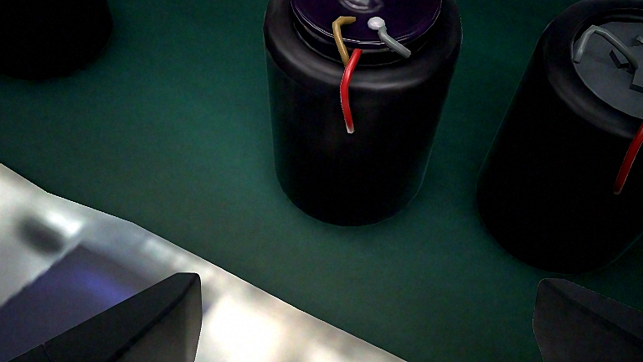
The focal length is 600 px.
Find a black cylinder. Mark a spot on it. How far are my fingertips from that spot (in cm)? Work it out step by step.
Where the fingertips would meet: at (368, 304), depth ≈ 10.8 cm
Black cylinder: at (322, 146), depth ≈ 19.5 cm
Ahead = object depth - fingertip depth = 19.5 - 10.8 = 8.7 cm
Right of the fingertips ≈ -0.8 cm
Down from the fingertips ≈ -3.4 cm
Distance = √(ahead² + right² + down²) = √(8.7² + (-0.8)² + (-3.4)²) = 9.4 cm
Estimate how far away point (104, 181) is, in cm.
25.0
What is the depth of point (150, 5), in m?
0.307
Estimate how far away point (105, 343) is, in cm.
7.3
